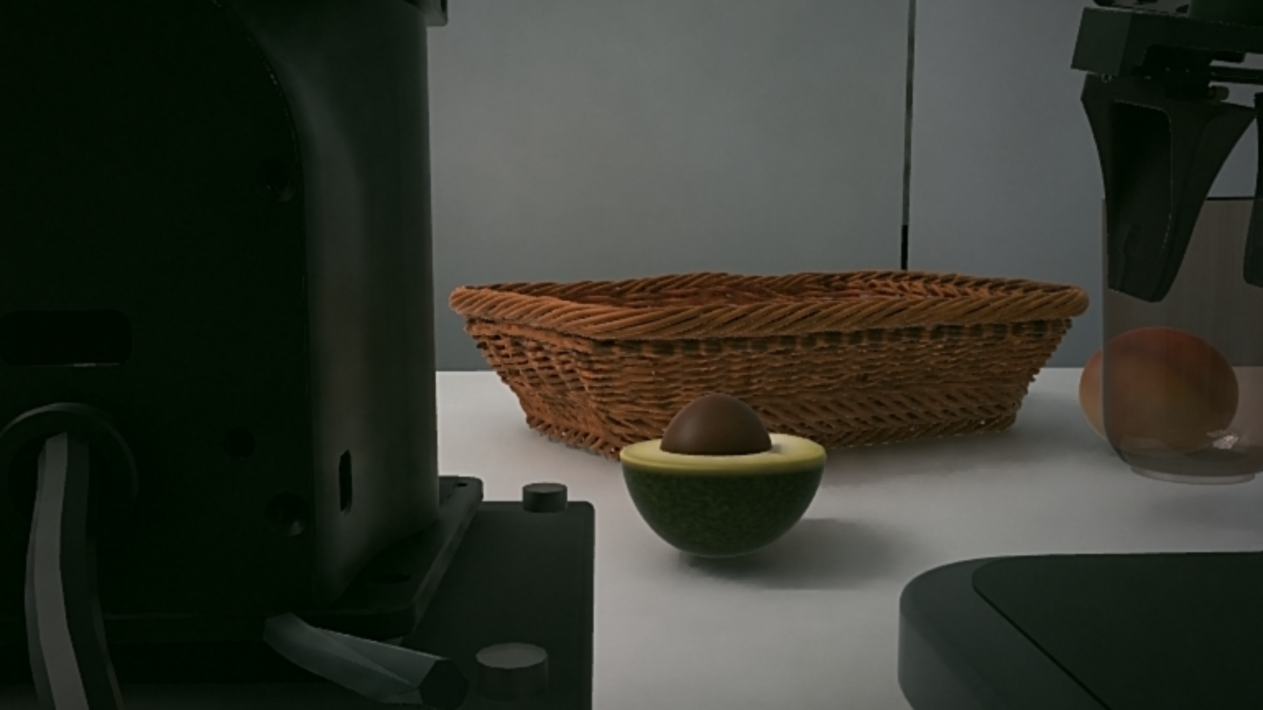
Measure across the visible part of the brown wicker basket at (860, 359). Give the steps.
Physical span ≈ 27.6 cm
Edges: (498, 375), (1058, 344)
Apparent span = √((1058 - 498)² + (375 - 344)²) = 561 px
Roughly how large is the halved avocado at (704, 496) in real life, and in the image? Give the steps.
Physical span ≈ 5.0 cm
Edges: (676, 548), (753, 410)
Apparent span = √((753 - 676)² + (548 - 410)²) = 158 px
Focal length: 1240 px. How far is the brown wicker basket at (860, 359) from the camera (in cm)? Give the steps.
Distance = focal length · physical span / apparent span = 1240 · 27.6 / 561 = 61.0 cm
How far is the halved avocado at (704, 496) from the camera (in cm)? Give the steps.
Distance = focal length · physical span / apparent span = 1240 · 5.0 / 158 = 39.2 cm
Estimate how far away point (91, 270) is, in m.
0.15
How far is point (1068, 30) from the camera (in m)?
0.99
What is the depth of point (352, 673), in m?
0.12
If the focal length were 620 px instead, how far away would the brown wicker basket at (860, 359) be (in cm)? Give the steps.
Distance = focal length · physical span / apparent span = 620 · 27.6 / 561 = 30.5 cm
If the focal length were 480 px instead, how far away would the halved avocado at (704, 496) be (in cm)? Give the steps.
Distance = focal length · physical span / apparent span = 480 · 5.0 / 158 = 15.2 cm
